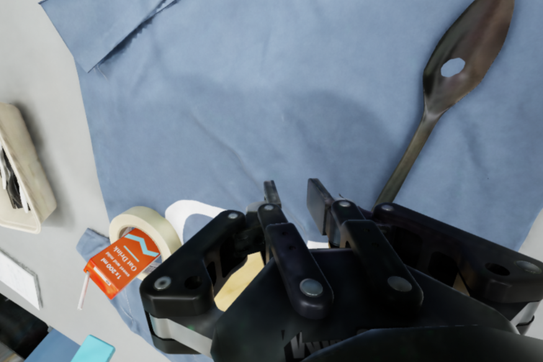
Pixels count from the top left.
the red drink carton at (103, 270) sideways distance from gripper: left: 19.1 cm
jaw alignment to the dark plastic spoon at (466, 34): right: 10.6 cm and up: 9.7 cm
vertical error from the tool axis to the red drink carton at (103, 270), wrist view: down: 13.0 cm
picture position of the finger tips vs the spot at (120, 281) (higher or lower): higher
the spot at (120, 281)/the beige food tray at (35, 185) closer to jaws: the spot at (120, 281)
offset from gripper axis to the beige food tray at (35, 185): left: 35.6 cm and down: 8.3 cm
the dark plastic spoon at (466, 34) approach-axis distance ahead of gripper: 2.0 cm
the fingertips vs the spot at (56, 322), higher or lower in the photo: higher
